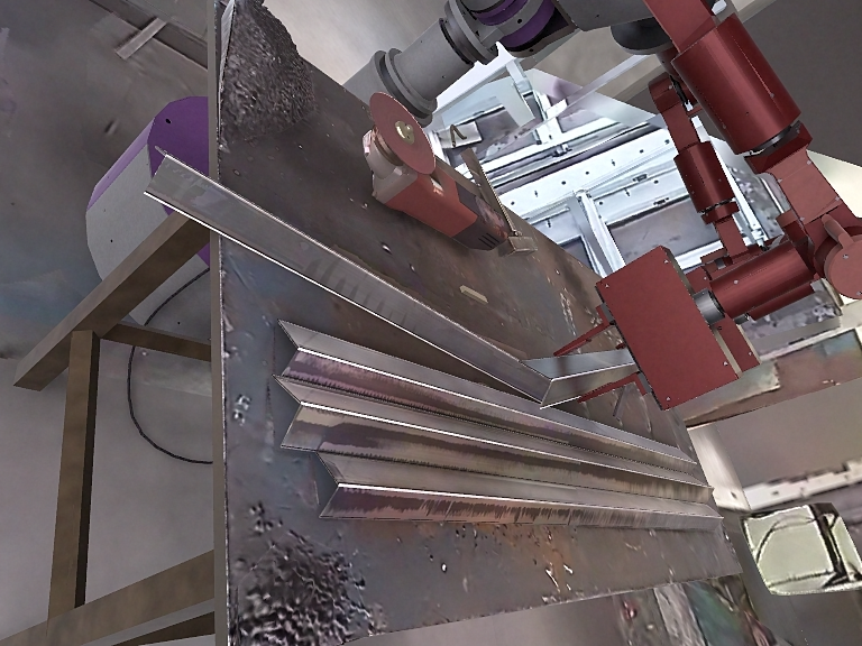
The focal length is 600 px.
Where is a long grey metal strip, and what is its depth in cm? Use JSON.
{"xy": [310, 257], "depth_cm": 54.4}
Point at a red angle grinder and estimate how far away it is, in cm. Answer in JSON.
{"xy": [387, 151], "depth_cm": 66.9}
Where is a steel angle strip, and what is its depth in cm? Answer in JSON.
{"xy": [445, 445], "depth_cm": 56.1}
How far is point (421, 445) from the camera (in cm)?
53.9
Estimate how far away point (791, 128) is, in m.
0.539
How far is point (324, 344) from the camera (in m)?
0.509
